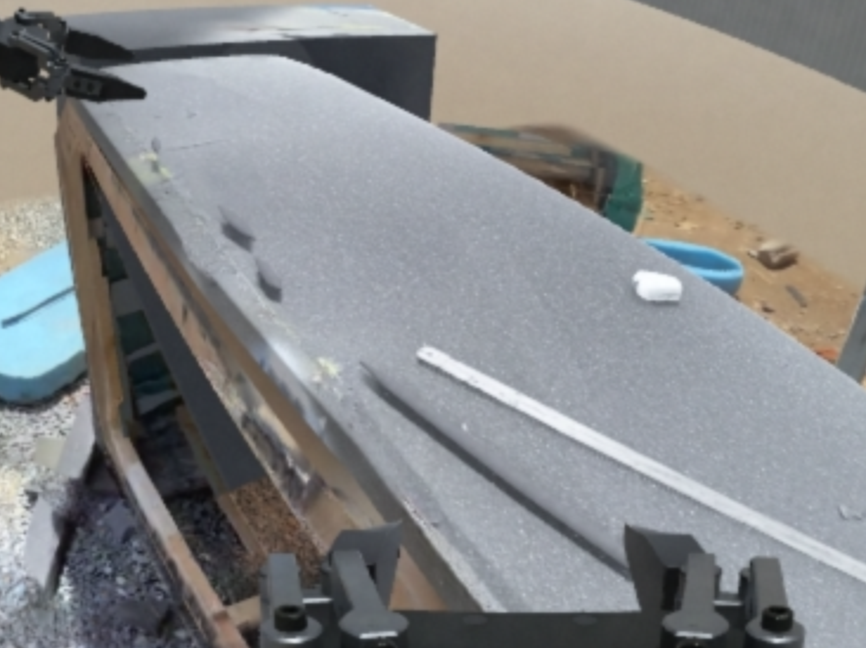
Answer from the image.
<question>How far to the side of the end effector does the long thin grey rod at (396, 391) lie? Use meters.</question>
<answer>0.057 m to the left</answer>
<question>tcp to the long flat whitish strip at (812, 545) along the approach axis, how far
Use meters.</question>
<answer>0.140 m</answer>
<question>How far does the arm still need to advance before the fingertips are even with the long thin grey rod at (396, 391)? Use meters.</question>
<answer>0.194 m</answer>
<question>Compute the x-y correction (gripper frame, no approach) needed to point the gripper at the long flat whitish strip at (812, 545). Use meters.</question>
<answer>0.164 m to the right, 0.061 m down</answer>
